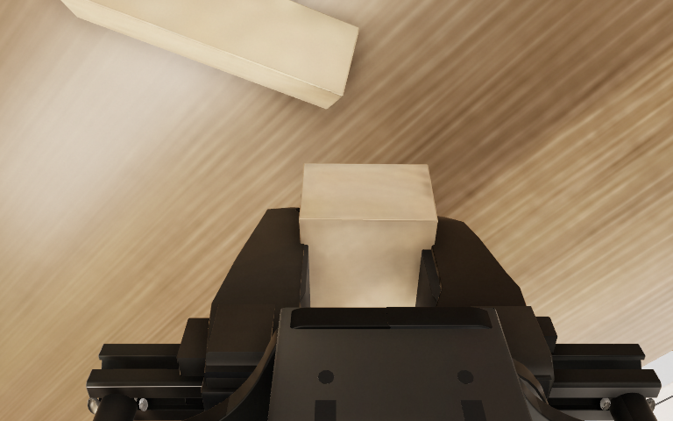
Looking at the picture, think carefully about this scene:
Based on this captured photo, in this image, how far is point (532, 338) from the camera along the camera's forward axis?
10.2 centimetres

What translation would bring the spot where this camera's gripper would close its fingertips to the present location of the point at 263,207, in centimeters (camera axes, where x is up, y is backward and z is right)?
(1.0, -5.5, -3.1)

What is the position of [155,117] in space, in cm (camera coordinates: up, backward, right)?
(2.9, -18.8, -5.6)

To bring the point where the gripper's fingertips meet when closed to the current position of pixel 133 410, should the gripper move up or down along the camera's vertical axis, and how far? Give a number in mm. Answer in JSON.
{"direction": "down", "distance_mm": 27}

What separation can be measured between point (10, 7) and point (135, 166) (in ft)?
0.19

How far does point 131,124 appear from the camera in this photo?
0.19 meters

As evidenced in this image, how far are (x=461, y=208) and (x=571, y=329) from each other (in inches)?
2.79

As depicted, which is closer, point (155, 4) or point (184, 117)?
point (155, 4)

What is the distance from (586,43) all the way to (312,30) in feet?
0.26

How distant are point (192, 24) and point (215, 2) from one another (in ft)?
0.04

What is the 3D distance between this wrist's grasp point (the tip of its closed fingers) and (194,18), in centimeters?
7.2

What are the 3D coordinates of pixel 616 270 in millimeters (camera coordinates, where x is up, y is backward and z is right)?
(-21, -214, 99)

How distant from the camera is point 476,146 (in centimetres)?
19.0

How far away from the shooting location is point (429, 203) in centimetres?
12.7

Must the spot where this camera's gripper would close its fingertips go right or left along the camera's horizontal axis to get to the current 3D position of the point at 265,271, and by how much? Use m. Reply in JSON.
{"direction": "left", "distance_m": 0.021}

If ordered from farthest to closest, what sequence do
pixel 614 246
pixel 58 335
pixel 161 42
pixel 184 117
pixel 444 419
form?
pixel 58 335
pixel 614 246
pixel 184 117
pixel 161 42
pixel 444 419

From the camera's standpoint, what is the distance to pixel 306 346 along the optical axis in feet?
0.23

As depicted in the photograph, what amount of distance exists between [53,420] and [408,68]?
0.22 metres

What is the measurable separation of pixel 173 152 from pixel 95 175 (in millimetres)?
28

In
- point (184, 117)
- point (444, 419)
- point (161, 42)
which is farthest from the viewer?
point (184, 117)

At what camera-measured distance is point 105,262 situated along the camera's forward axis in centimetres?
21.8

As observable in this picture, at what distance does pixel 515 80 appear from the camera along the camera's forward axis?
17.8 centimetres

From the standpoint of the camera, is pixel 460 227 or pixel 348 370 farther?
pixel 460 227

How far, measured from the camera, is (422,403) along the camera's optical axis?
6.4cm

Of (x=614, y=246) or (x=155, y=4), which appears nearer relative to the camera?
(x=155, y=4)

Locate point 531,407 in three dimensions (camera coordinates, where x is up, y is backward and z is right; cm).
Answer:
(-2.6, -8.1, 2.6)

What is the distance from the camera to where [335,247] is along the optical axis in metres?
0.13
